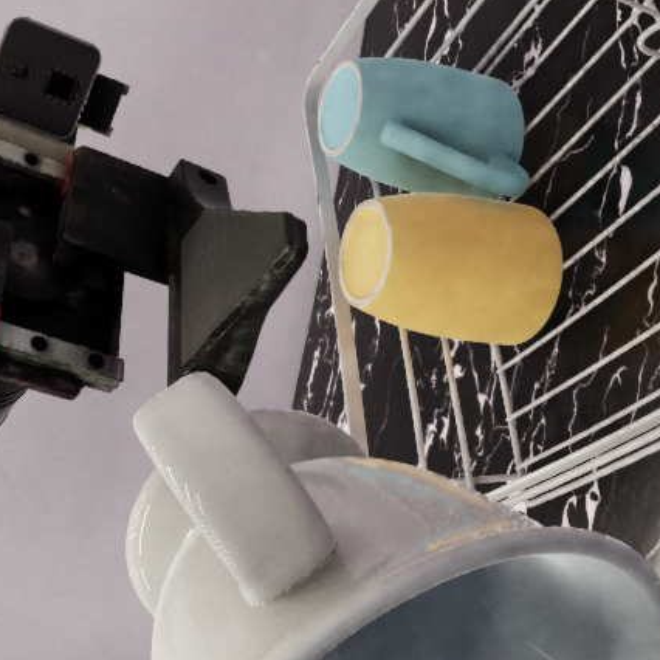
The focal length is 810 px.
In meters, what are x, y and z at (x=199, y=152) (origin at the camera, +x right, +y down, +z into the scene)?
(-0.120, -0.164, 0.730)

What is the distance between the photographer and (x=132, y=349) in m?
0.750

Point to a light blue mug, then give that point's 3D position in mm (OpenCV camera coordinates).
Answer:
(402, 106), at (41, -121, 433)

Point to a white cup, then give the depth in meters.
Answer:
(439, 648), 0.172 meters

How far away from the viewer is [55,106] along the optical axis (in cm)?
30.3

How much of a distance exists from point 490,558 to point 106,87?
28.2 centimetres

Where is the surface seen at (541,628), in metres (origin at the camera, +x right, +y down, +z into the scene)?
(0.042, 0.058, 0.149)

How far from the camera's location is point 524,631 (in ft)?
0.505

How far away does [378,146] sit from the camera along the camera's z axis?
0.441m

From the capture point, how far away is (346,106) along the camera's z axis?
0.451 metres

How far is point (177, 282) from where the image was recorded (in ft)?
0.889

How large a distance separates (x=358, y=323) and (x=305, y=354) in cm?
9.5

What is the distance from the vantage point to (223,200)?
0.296 m

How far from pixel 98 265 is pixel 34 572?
598mm

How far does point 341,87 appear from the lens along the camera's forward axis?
0.458 metres

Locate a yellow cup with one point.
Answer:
(451, 275)

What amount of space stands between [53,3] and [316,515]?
0.663m
